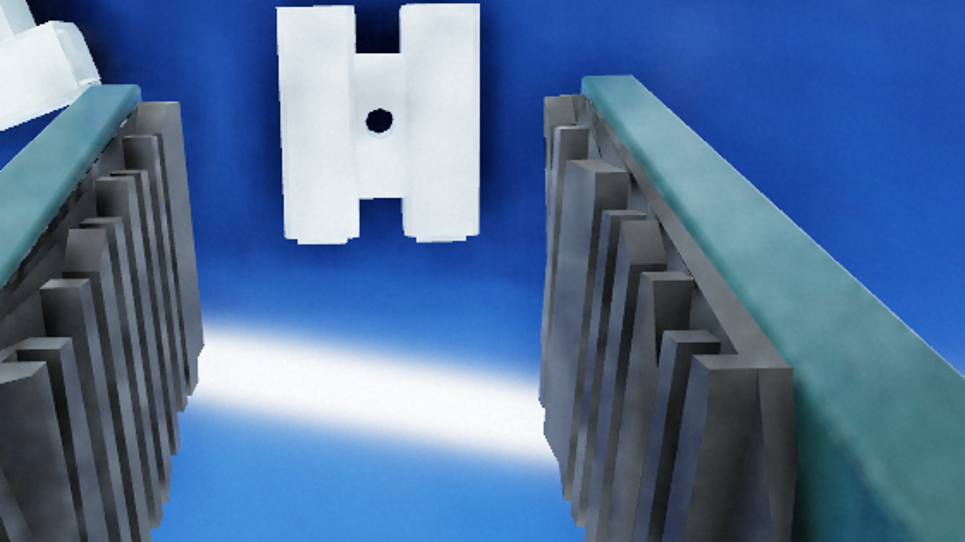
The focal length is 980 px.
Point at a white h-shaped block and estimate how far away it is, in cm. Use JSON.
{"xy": [418, 100], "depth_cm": 8.5}
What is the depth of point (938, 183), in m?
0.094
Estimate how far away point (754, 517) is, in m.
0.041
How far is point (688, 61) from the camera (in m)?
0.092
